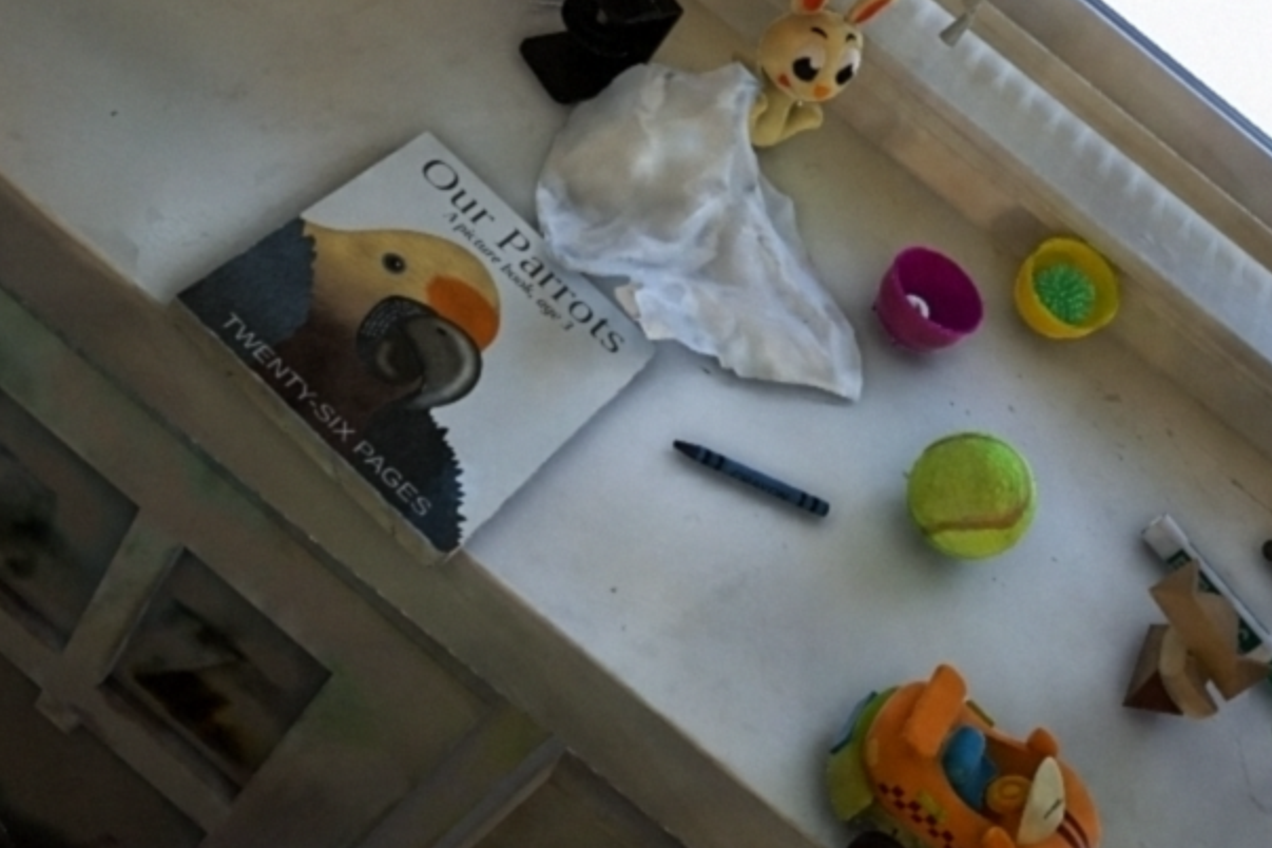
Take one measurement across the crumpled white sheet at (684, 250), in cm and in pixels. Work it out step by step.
Actual size ≈ 17.2 cm
Edge pixels: (619, 74), (728, 368)
Size in pixels = √((728 - 619)² + (368 - 74)²) = 314 px
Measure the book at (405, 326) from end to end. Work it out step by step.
Actual size ≈ 15.9 cm
Edge pixels: (293, 218), (546, 461)
Size in pixels = √((546 - 293)² + (461 - 218)²) = 351 px
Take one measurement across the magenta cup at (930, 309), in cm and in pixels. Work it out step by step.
Actual size ≈ 5.7 cm
Edge pixels: (898, 255), (952, 345)
Size in pixels = √((952 - 898)² + (345 - 255)²) = 105 px
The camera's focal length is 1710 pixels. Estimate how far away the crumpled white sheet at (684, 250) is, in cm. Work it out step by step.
Depth = focal length × actual size / size in pixels = 1710 × 17.2 / 314 = 93.7 cm
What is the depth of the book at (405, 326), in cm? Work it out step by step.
Depth = focal length × actual size / size in pixels = 1710 × 15.9 / 351 = 77.5 cm
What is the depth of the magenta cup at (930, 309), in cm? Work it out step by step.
Depth = focal length × actual size / size in pixels = 1710 × 5.7 / 105 = 92.8 cm
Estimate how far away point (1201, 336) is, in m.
1.010
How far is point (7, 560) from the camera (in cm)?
95.6
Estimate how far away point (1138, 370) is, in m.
1.040
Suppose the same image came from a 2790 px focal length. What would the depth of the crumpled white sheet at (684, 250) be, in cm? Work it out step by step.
Depth = focal length × actual size / size in pixels = 2790 × 17.2 / 314 = 152.8 cm
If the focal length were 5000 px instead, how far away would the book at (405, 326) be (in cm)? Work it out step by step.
Depth = focal length × actual size / size in pixels = 5000 × 15.9 / 351 = 226.5 cm
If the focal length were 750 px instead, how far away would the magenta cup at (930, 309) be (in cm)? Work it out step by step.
Depth = focal length × actual size / size in pixels = 750 × 5.7 / 105 = 40.7 cm
